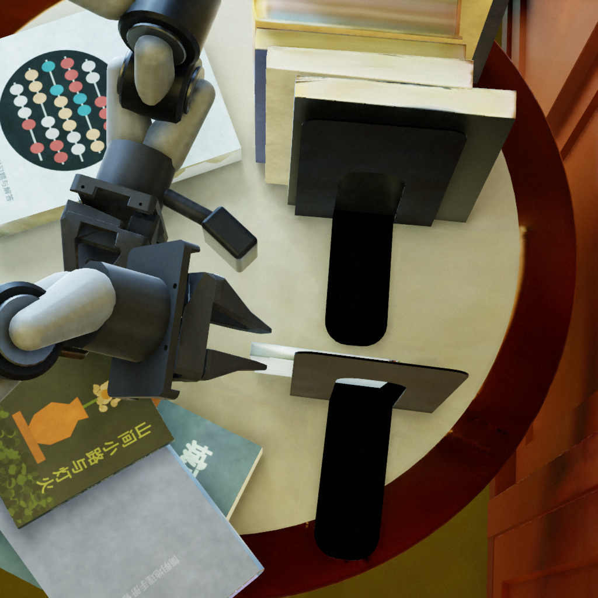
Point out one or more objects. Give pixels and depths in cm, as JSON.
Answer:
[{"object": "black bookend", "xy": [419, 152], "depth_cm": 87.7}]

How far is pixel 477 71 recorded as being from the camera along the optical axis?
1045 mm

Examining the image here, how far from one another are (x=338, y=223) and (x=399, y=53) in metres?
0.21

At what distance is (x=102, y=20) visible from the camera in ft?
3.44

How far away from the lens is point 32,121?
101.8 centimetres

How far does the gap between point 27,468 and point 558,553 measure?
0.43m

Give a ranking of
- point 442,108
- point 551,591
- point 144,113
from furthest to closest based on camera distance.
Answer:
point 551,591 > point 144,113 > point 442,108

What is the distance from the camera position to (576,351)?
108.9 centimetres

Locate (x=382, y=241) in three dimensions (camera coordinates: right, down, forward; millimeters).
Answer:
(71, -49, 1024)

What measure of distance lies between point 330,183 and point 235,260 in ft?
0.33

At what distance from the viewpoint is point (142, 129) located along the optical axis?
938 mm

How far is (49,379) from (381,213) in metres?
0.32

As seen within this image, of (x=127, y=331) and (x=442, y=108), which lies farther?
(x=442, y=108)

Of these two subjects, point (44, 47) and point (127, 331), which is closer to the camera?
point (127, 331)

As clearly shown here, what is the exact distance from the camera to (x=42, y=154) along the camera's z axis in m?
1.01

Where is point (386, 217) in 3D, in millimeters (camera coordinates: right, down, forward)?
(75, -70, 1030)

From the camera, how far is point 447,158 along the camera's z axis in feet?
2.90

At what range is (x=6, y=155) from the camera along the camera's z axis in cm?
100.9
